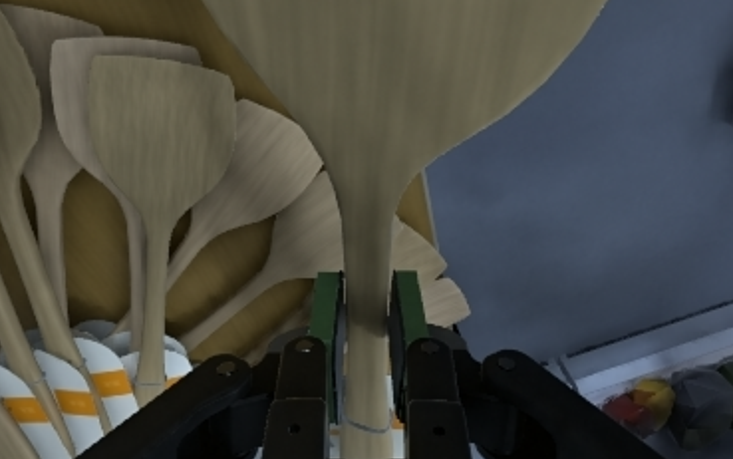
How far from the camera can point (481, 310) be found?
60.27 inches

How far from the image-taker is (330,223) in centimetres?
38.1

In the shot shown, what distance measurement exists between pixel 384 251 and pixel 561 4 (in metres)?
0.079

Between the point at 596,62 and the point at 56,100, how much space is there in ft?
3.499

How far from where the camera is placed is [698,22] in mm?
1009

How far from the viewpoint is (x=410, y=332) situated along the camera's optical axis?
0.137 metres

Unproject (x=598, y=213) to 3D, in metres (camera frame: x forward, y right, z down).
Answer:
(1.348, 0.654, -0.060)

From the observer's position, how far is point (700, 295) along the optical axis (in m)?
1.736

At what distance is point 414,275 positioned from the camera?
0.166 m

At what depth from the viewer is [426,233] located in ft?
1.399

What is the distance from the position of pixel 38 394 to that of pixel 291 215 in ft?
0.719

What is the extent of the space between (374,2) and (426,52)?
0.014 m

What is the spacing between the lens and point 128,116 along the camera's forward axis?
28.1 cm

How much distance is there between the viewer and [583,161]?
1.209 m

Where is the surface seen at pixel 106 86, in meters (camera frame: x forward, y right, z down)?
(0.266, -0.148, -0.084)

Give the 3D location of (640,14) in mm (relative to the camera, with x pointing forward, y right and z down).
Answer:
(969, 581, -462)
